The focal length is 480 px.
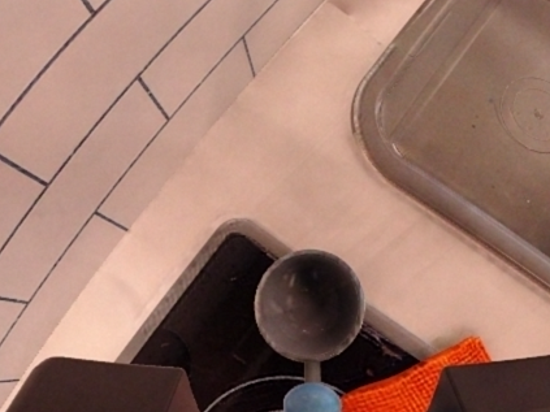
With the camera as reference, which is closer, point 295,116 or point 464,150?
point 295,116

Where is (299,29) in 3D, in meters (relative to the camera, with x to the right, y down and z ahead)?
(0.013, -0.094, 0.243)

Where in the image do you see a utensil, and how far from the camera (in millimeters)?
[307, 294], 170 millimeters

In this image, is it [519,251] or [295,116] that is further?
[295,116]

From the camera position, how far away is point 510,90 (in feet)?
0.94

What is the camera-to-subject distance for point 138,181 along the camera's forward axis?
0.674ft

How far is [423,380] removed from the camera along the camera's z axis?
18.1 cm

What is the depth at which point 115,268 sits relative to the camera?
220mm

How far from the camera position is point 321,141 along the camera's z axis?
225mm

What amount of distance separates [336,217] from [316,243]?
0.01 m

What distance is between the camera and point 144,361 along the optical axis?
7.97 inches

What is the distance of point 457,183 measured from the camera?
0.27m

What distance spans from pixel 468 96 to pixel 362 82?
10.4cm

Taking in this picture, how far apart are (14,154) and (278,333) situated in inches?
4.13

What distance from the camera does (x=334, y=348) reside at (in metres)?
0.15

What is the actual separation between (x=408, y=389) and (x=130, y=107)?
0.510 ft

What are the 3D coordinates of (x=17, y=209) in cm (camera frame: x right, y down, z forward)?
(-8.8, 0.2, 14.6)

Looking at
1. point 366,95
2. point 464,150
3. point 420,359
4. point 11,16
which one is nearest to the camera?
point 11,16
